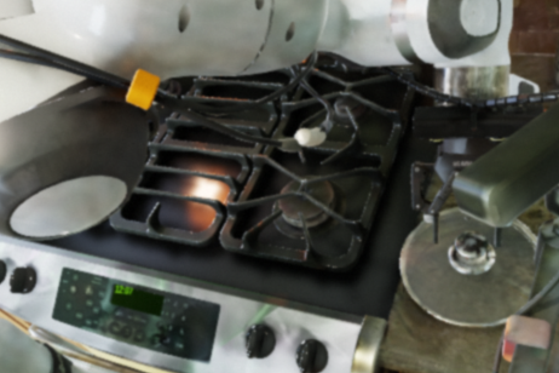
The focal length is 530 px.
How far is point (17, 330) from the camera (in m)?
0.619
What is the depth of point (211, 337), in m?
0.767
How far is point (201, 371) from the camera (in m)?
0.765
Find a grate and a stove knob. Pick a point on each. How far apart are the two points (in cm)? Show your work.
Grate: pixel (234, 245), depth ≈ 79.6 cm
Stove knob: pixel (318, 357), depth ≈ 69.7 cm
Offset across the image ≈ 19.2 cm
Depth offset = 79.6 − 69.7 = 9.9 cm
Total distance = √(offset across the image² + depth offset²) = √(19.2² + 9.9²) = 21.6 cm
